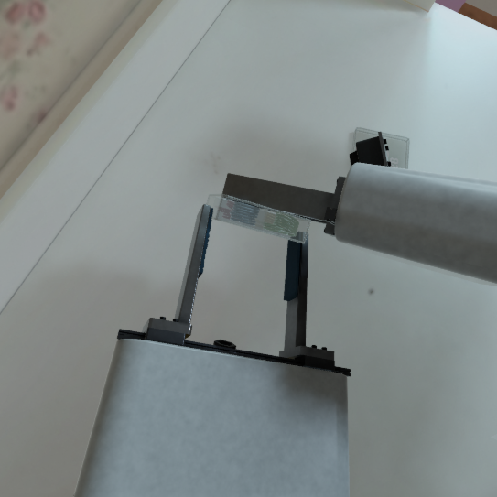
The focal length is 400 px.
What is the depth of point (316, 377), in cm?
26.1
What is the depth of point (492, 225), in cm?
17.6
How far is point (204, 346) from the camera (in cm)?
25.1
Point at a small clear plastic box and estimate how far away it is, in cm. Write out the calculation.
Position in the image: (284, 224)
Edges: (253, 230), (260, 205)
Size in the image = √((260 - 253)² + (230 - 205)²) = 26 px
Real size ≈ 1.9 cm
Depth = focal length × real size / size in the image = 400 × 1.9 / 26 = 29.2 cm
